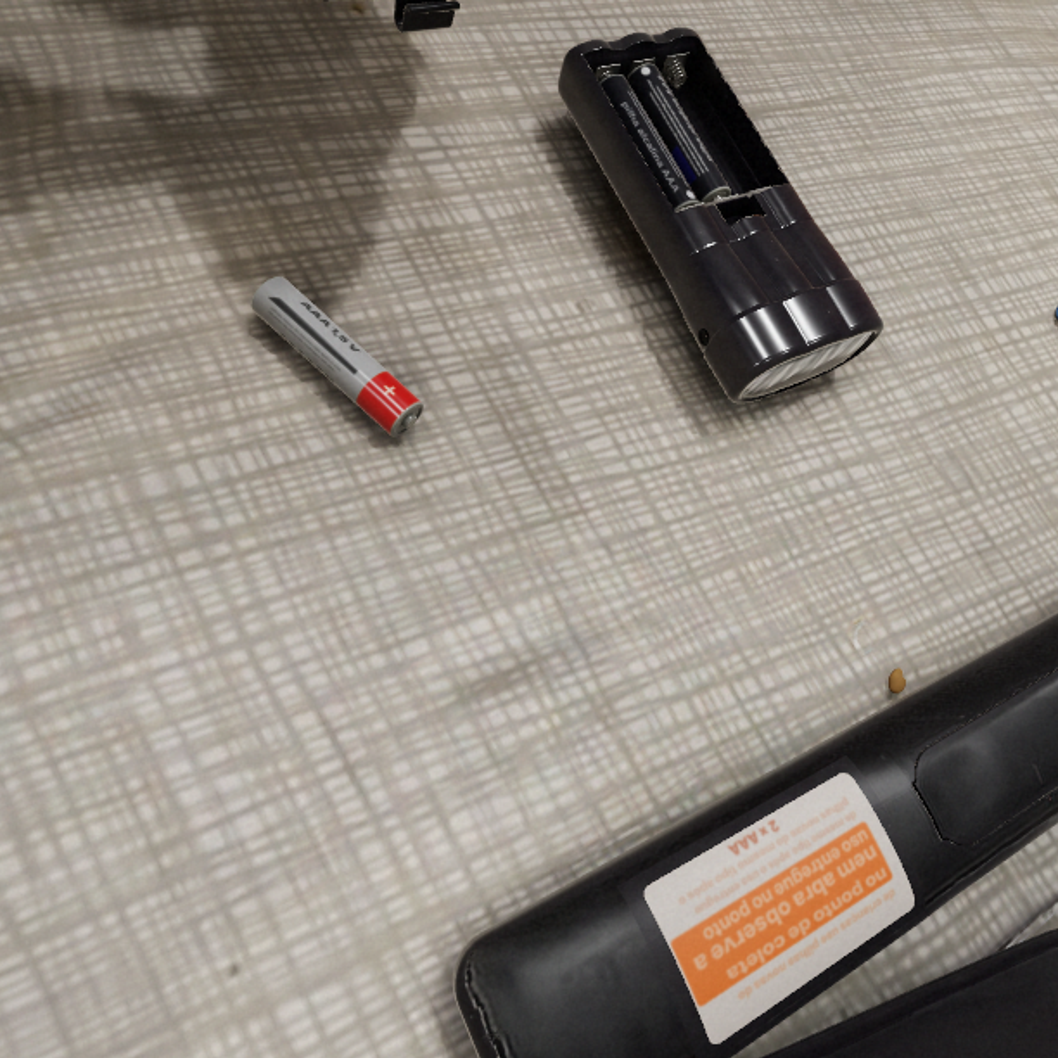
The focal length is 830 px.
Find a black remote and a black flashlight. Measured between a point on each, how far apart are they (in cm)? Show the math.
Black remote: at (593, 977), depth ~ 15.0 cm
Black flashlight: at (796, 286), depth ~ 20.8 cm
Offset across the image ~ 15.1 cm
Depth offset = 20.8 - 15.0 = 5.8 cm
Straight-line distance = sqrt(offset across the image**2 + depth offset**2) = sqrt(15.1**2 + 5.8**2) = 16.2 cm
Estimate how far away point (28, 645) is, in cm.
15.9
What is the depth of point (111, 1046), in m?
0.14
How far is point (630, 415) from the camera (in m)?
0.21
